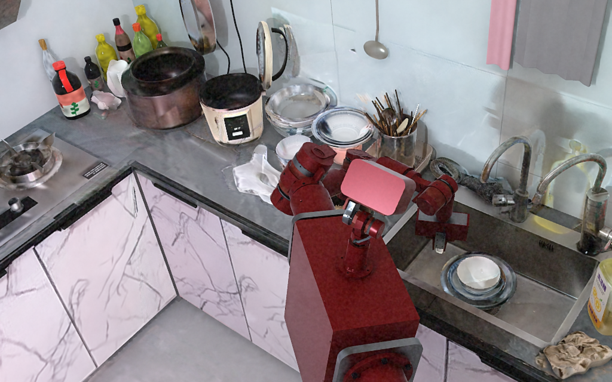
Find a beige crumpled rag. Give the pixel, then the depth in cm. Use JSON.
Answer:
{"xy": [571, 356], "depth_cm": 170.1}

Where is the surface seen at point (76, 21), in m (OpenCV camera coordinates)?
(-0.888, -0.657, 2.716)

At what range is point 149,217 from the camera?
2.662 metres

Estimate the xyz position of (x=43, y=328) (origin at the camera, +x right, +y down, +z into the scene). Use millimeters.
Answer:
(-906, 476, 2423)

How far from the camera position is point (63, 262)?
93.86 inches

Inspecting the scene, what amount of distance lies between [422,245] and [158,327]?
124.0 cm

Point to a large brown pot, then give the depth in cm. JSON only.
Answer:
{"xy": [154, 98], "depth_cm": 248.2}

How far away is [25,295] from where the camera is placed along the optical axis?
90.71 inches

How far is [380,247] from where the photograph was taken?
4.513 feet

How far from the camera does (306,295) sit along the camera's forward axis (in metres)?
1.368

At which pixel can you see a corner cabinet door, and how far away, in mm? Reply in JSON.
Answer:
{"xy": [192, 265], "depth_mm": 2660}

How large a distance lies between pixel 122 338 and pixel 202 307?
0.331 meters

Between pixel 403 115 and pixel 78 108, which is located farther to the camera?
pixel 78 108

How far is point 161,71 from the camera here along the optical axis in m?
2.704

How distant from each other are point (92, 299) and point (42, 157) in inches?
21.35

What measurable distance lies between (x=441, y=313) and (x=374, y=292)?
641mm

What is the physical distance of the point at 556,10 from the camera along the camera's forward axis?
168.4 centimetres

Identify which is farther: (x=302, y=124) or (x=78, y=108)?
(x=78, y=108)

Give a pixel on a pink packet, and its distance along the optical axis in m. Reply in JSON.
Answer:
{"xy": [113, 103], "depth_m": 2.688}

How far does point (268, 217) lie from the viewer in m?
2.197

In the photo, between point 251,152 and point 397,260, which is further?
point 251,152

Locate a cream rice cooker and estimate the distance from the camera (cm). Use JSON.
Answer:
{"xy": [239, 126], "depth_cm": 237.9}
